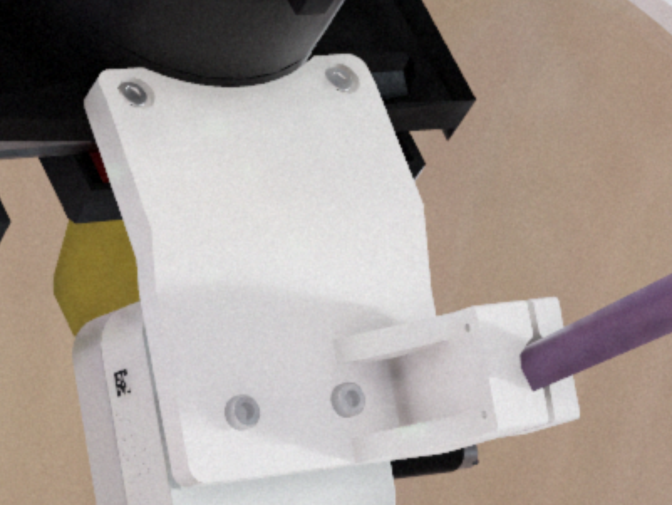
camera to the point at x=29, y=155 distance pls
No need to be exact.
64 cm

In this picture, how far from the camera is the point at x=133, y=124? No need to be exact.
63 cm

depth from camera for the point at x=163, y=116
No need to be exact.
64 cm

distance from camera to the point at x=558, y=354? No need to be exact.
62 cm

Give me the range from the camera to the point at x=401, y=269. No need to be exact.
65 cm

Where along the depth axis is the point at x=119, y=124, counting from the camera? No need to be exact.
63 cm

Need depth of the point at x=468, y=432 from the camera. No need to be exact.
63 cm

